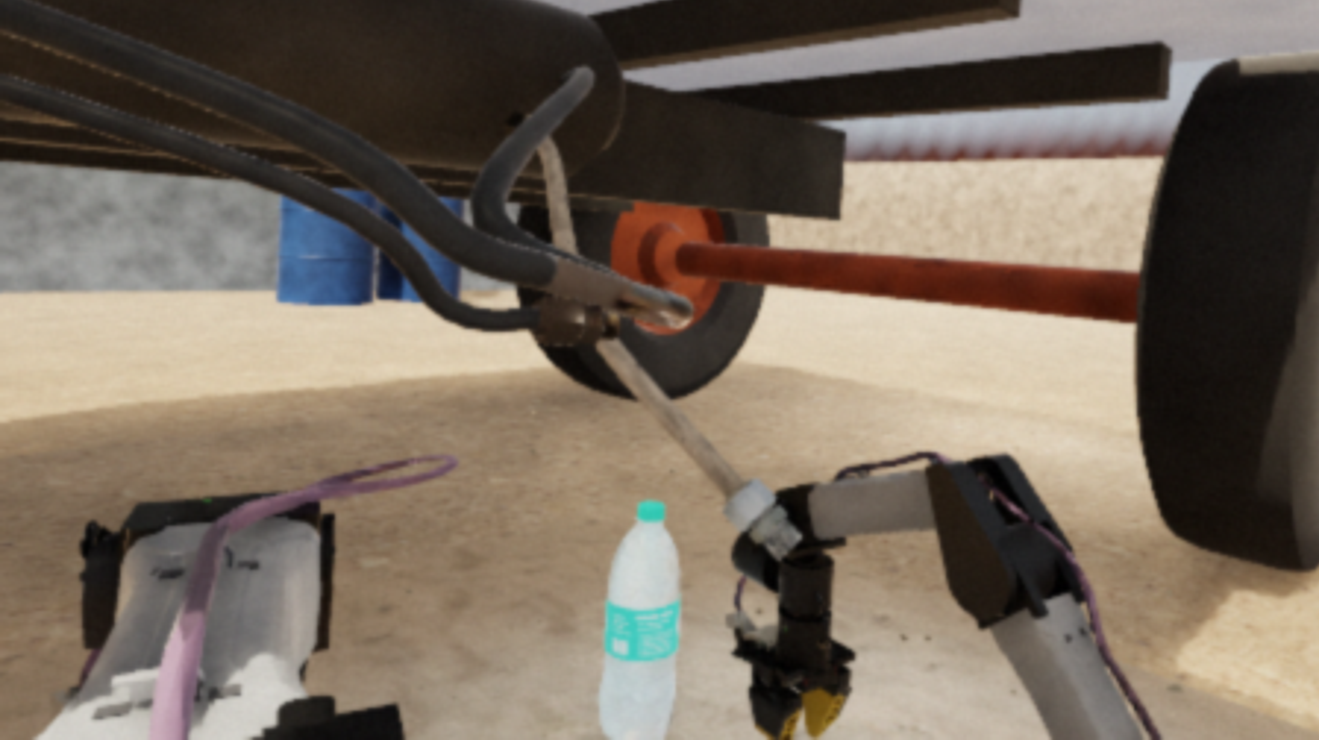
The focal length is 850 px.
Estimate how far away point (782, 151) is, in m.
1.910
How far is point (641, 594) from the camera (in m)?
0.931
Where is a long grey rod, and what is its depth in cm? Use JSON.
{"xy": [694, 450], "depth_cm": 52.9}
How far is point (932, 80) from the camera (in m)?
1.695
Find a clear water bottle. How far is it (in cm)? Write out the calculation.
Pixel: (644, 665)
Edges: (605, 627), (678, 631)
Apparent span = sqrt((678 - 605)**2 + (631 - 627)**2) = 73 px
True span ~ 8.1 cm
Distance from the camera = focal length * true span / apparent span = 850 * 8.1 / 73 = 94.3 cm
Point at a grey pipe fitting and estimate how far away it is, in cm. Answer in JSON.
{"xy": [777, 541], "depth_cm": 50.7}
